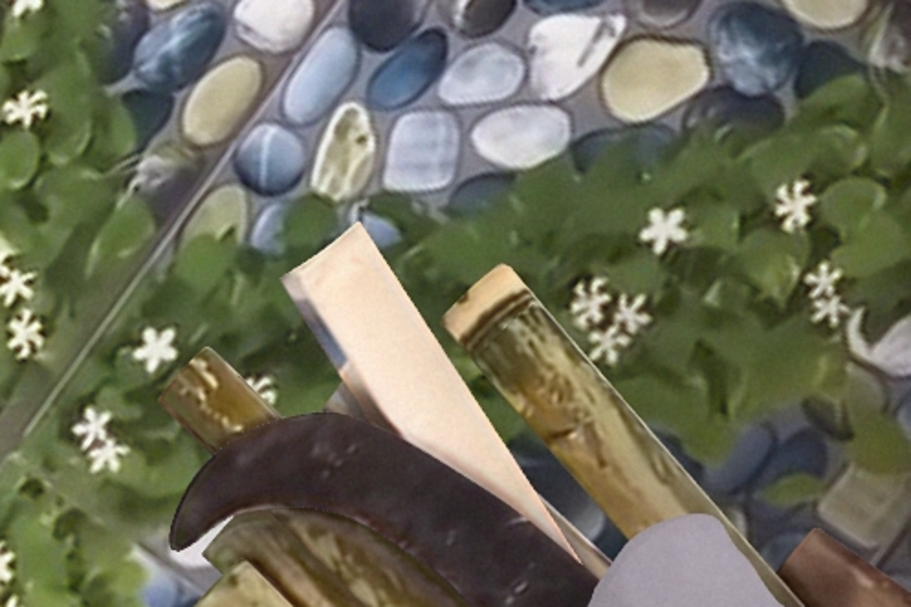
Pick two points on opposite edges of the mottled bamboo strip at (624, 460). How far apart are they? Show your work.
Actual span: about 3.4 cm
Opposite edges: (588, 493), (654, 435)
Apparent span = sqrt((654 - 588)^2 + (493 - 435)^2) = 88 px
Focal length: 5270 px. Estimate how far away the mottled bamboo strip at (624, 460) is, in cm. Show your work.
Depth = focal length * actual span / apparent span = 5270 * 3.4 / 88 = 203.6 cm
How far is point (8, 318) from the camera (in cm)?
252.4
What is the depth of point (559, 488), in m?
2.364
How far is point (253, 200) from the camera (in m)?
2.487
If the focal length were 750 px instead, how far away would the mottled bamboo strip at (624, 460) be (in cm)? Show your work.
Depth = focal length * actual span / apparent span = 750 * 3.4 / 88 = 29.0 cm
